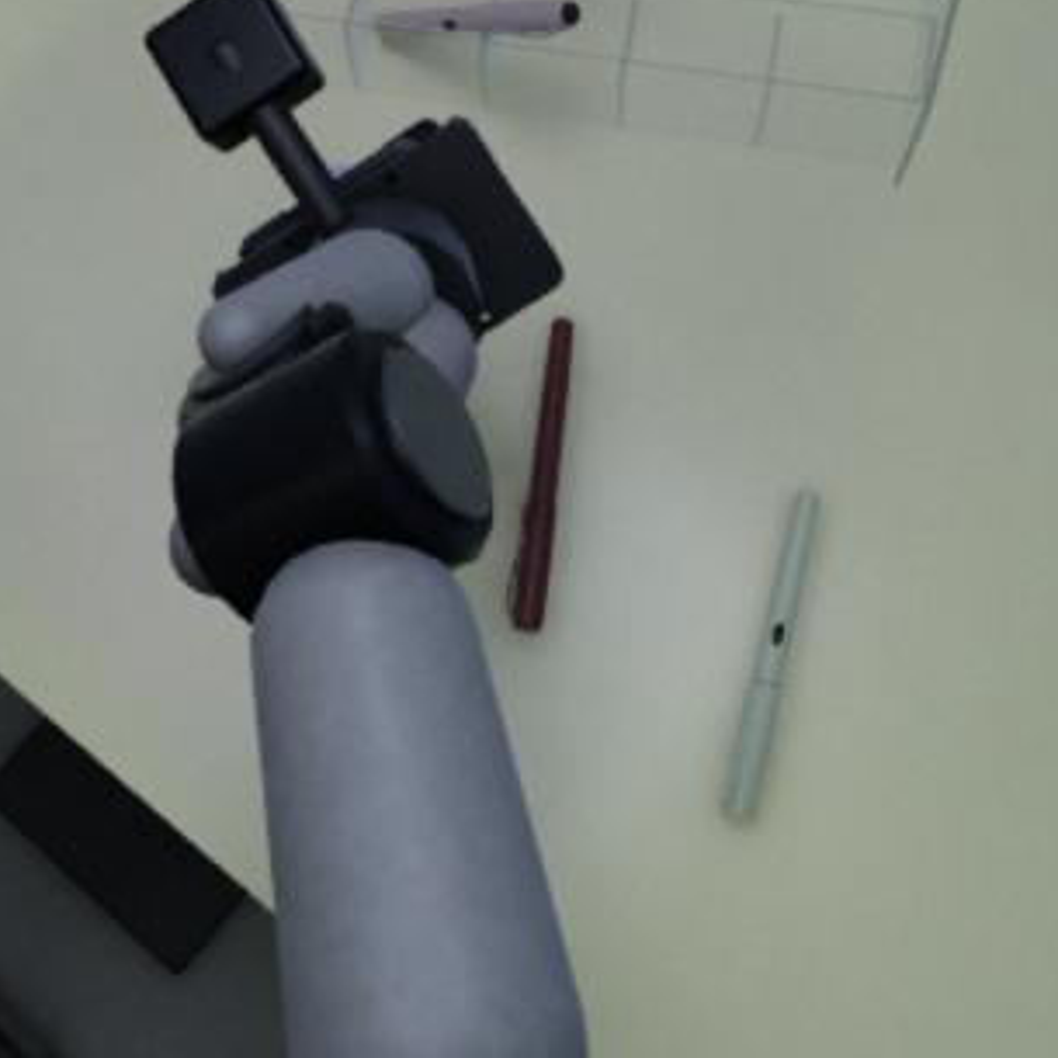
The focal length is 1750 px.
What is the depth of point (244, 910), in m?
1.244
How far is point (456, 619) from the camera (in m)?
0.395
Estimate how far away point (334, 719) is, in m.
0.374
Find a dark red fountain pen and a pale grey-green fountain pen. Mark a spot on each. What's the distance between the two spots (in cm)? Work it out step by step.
Dark red fountain pen: at (539, 535), depth ≈ 73.9 cm
Pale grey-green fountain pen: at (751, 761), depth ≈ 70.5 cm
Difference across the image ≈ 12.1 cm
Depth difference = 73.9 − 70.5 = 3.4 cm
Distance = √(difference across the image² + depth difference²) = √(12.1² + 3.4²) = 12.6 cm
